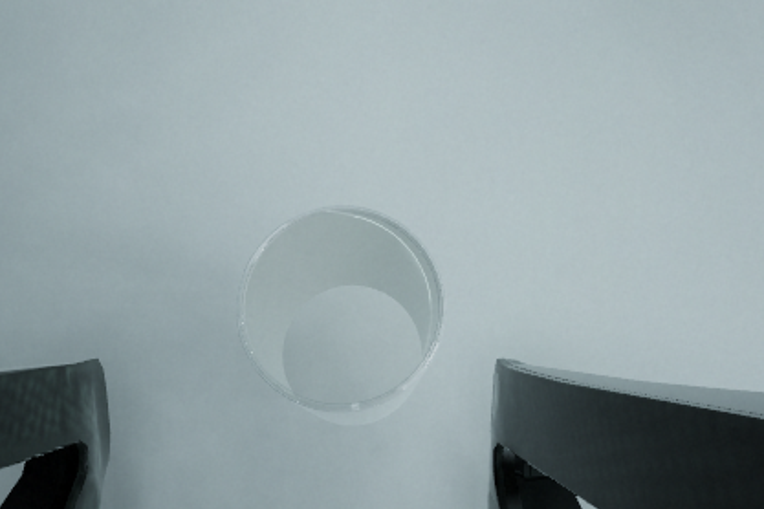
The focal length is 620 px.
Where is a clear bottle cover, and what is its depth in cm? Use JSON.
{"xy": [352, 295], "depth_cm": 6.8}
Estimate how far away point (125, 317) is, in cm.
11.0
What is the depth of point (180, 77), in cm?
12.5
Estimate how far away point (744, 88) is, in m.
0.120
